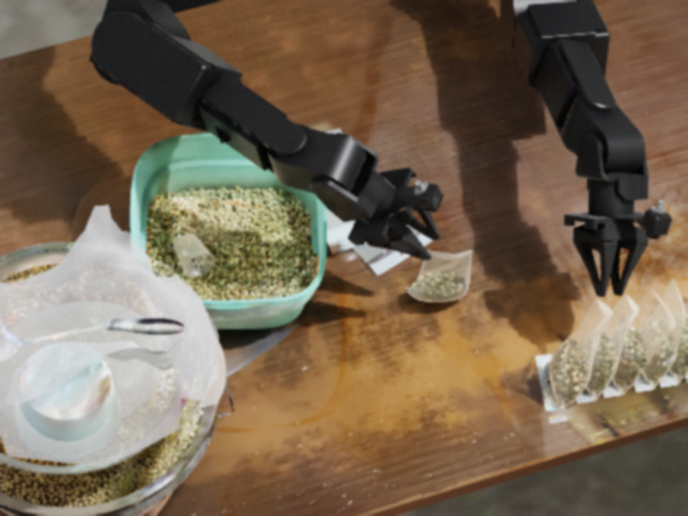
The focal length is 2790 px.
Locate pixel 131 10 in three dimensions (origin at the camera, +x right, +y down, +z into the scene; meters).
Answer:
(-0.266, -0.310, 3.482)

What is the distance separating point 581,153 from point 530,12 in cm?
25.3

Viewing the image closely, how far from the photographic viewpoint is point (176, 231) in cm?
359.8

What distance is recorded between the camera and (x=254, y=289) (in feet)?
11.602

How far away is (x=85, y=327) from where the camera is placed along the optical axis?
10.705ft

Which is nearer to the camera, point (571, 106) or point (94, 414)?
point (94, 414)

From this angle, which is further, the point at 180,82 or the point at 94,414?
the point at 180,82

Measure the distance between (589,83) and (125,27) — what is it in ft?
1.907

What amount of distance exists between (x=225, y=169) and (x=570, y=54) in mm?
478

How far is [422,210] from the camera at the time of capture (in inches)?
135.54

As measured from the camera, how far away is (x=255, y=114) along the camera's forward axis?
11.156 ft

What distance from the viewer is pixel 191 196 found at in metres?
3.647

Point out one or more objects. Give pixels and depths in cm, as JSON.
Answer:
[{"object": "utensil", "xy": [165, 329], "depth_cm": 324.1}, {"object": "filled bean bag", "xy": [573, 363], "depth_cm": 348.2}, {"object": "crumpled plastic cover sheet", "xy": [58, 307], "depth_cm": 328.7}, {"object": "small clear plastic cup", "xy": [188, 250], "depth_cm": 354.1}, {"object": "clear plastic bag", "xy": [445, 286], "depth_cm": 354.0}]

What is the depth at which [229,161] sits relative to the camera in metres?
3.632

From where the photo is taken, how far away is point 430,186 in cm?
336.0

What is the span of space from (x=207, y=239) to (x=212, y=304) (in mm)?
161

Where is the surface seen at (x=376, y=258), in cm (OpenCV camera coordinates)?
(4.3, 0.1, 363.5)
